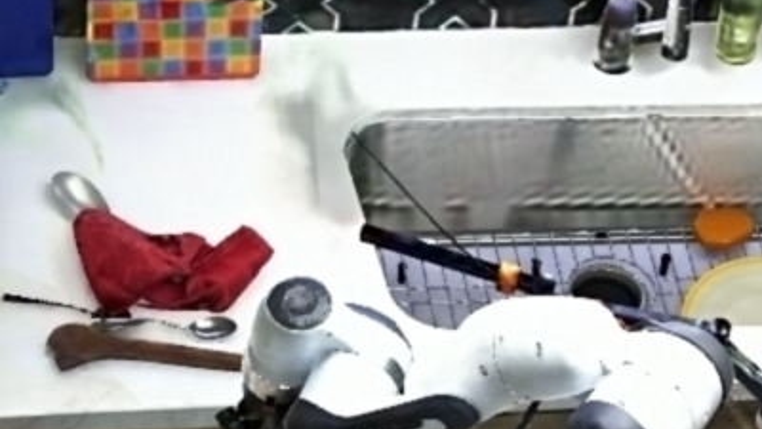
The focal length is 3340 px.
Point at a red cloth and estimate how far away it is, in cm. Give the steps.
Location: (210, 273)
Edge pixels: (80, 258), (253, 278)
Apparent size = √((253 − 80)² + (278 − 258)²) = 174 px
Real size ≈ 21.6 cm
Distance = focal length × real size ÷ apparent size = 3340 × 21.6 ÷ 174 = 414.6 cm
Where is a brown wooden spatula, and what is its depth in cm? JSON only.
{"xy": [82, 344], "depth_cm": 405.4}
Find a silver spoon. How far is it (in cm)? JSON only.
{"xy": [197, 326], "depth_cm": 410.0}
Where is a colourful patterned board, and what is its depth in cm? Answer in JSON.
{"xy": [147, 8], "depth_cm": 433.3}
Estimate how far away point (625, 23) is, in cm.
446.7
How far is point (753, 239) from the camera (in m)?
4.691
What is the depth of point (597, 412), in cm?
336.8
